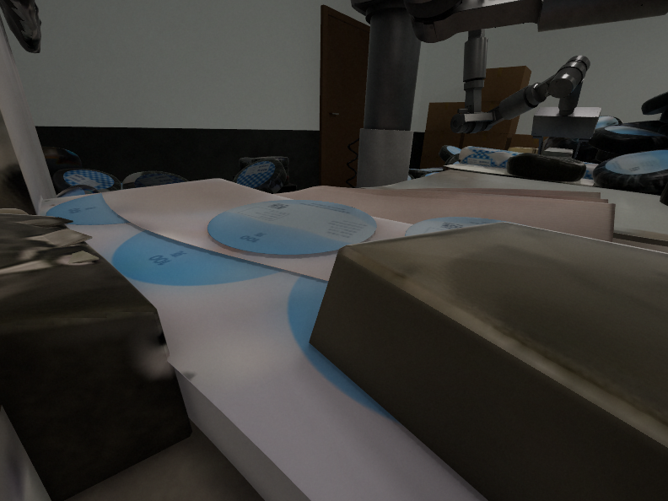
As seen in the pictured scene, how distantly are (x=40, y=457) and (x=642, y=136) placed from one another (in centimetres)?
135.4

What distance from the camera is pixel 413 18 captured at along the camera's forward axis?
30.7cm

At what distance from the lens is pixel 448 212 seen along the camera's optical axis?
13.38 inches

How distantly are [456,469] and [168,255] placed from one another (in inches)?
7.93

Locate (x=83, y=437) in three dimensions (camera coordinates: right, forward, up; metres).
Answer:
(-0.092, 0.111, -0.068)

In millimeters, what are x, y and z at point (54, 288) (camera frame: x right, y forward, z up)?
(-104, 109, -14)

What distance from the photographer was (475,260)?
0.367ft

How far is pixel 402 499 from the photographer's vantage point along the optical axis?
76mm

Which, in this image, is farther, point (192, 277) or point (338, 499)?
point (192, 277)

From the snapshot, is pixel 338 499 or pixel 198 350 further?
pixel 198 350

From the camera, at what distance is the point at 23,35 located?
16.61 inches

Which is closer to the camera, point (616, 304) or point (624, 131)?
point (616, 304)

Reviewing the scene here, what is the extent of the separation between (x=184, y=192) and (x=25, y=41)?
393mm

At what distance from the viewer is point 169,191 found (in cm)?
35.7

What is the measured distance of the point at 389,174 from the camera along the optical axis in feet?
2.658

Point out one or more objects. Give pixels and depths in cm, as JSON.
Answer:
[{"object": "round blue label", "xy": [319, 220], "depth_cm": 26.5}, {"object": "dark disc", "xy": [557, 172], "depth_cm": 76.4}, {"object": "dark mottled block", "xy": [62, 298], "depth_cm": 10.4}]

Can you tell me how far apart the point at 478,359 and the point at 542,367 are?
14 millimetres

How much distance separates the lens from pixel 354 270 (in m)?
0.107
